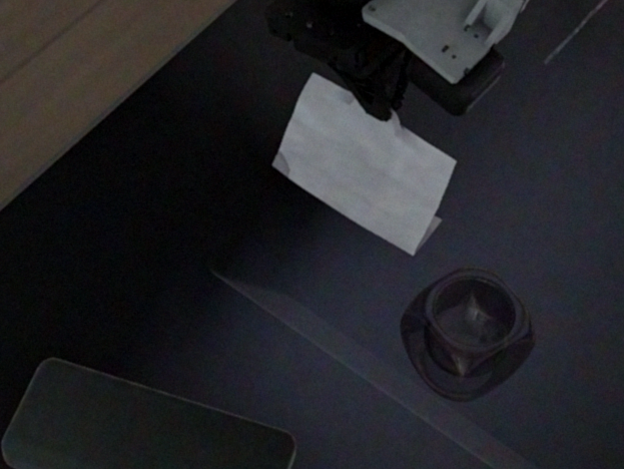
1. What is the distance between the camera and the spot at pixel (82, 446) in centimeters?
roughly 87cm
2. How far are the white tissue at (373, 170) and the dark green rectangular case at (65, 410) from each other in centimeters?
roughly 25cm
3. Range to the spot at pixel (154, 430) in centimeters?
roughly 88cm
4. Let me check the distance from the spot at pixel (57, 439) to the dark glass container at (477, 322). (Unit: centimeters)
roughly 26cm
5. The spot at pixel (322, 191) is how far from the spot at pixel (386, 32) in centimeters?
roughly 18cm
6. What's the camera depth reading for the white tissue at (373, 170) in centimeters?
roughly 100cm
